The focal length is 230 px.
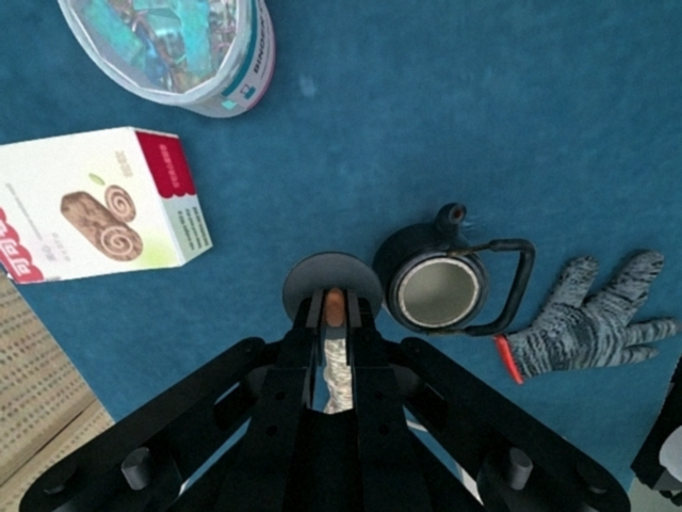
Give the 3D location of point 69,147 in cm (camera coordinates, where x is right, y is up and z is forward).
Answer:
(-18.6, 7.4, 16.0)

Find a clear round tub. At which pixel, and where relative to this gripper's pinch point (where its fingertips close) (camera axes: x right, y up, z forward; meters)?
[233, 100], offset (-0.072, 0.139, 0.030)

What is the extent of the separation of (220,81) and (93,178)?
121mm

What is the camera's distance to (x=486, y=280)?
17.2 cm

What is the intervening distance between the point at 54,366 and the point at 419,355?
40.31 inches

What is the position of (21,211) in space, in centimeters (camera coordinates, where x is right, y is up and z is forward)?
(-24.2, 3.4, 17.7)

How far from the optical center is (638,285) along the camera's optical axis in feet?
0.704

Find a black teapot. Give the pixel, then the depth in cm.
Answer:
[438,264], 22.4 cm

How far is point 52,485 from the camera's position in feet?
0.160

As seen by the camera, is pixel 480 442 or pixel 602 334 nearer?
pixel 480 442

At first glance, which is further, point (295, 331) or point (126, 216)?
point (126, 216)

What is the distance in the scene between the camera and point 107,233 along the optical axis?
0.181 meters

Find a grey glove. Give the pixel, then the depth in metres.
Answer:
(551, 348), 0.245 metres

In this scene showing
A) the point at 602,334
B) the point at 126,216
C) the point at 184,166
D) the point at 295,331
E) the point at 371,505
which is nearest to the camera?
the point at 371,505

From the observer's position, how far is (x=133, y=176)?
0.166 m

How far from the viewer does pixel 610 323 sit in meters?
0.231

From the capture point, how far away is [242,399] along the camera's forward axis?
9.0cm

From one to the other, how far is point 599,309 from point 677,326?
8.8 cm

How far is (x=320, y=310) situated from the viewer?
0.370 ft

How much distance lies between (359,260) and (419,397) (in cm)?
7.0
